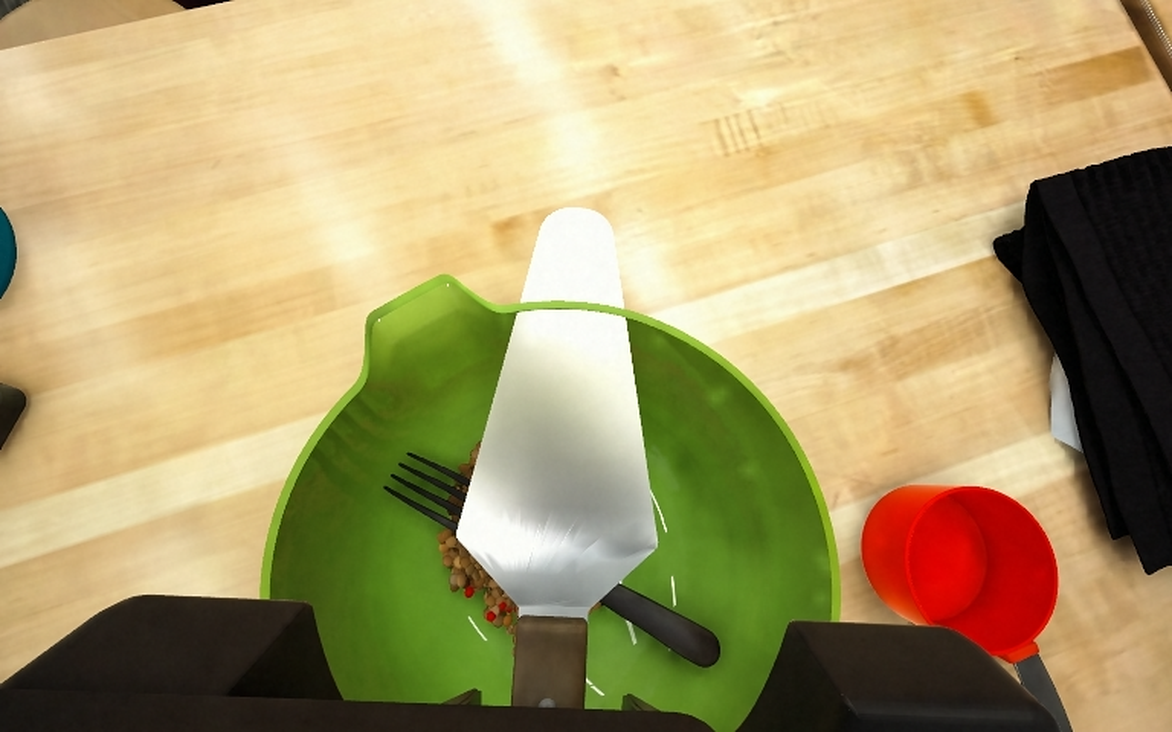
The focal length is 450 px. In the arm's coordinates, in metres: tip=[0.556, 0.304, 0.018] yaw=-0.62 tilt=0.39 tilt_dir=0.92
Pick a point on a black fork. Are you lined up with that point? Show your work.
Black fork: at (629, 606)
Going straight down, the gripper lands at: (552, 697)
Offset right in the image ≈ 0.031 m
Offset up in the image ≈ 0.010 m
Image right, in the arm's axes = (cos(yaw), sin(yaw)) = (cos(-0.62), sin(-0.62)) = (0.814, -0.581)
Image up, in the arm's axes = (-sin(yaw), cos(yaw)) = (0.581, 0.814)
Move = offset right × image right + offset up × image up = 0.031 × (0.814, -0.581) + 0.010 × (0.581, 0.814) = (0.031, -0.010) m
New position = tip + move = (0.556, 0.304) + (0.031, -0.010) = (0.587, 0.294) m
Distance to move = √(0.031² + (-0.010)²) = 0.033 m
Lined up (within 0.02 m)? 0.033 ≥ 0.02, so no
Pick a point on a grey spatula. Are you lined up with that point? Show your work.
Grey spatula: at (568, 523)
Going straight down, the gripper lands at: (552, 697)
Offset right in the image ≈ 0.002 m
Offset up in the image ≈ 0.053 m
Image right, in the arm's axes = (cos(yaw), sin(yaw)) = (cos(-0.62), sin(-0.62)) = (0.814, -0.581)
Image up, in the arm's axes = (-sin(yaw), cos(yaw)) = (0.581, 0.814)
Move = offset right × image right + offset up × image up = 0.002 × (0.814, -0.581) + 0.053 × (0.581, 0.814) = (0.032, 0.042) m
New position = tip + move = (0.556, 0.304) + (0.032, 0.042) = (0.588, 0.346) m
Distance to move = √(0.032² + 0.042²) = 0.053 m
Lined up (within 0.02 m)? 0.053 ≥ 0.02, so no
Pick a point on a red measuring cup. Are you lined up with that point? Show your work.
Red measuring cup: at (977, 563)
Going straight down, the gripper lands at: (552, 697)
Offset right in the image ≈ 0.223 m
Offset up in the image ≈ 0.025 m
Image right, in the arm's axes = (cos(yaw), sin(yaw)) = (cos(-0.62), sin(-0.62)) = (0.814, -0.581)
Image up, in the arm's axes = (-sin(yaw), cos(yaw)) = (0.581, 0.814)
Move = offset right × image right + offset up × image up = 0.223 × (0.814, -0.581) + 0.025 × (0.581, 0.814) = (0.196, -0.109) m
New position = tip + move = (0.556, 0.304) + (0.196, -0.109) = (0.752, 0.195) m
Distance to move = √(0.196² + (-0.109)²) = 0.224 m
Lined up (within 0.02 m)? 0.224 ≥ 0.02, so no
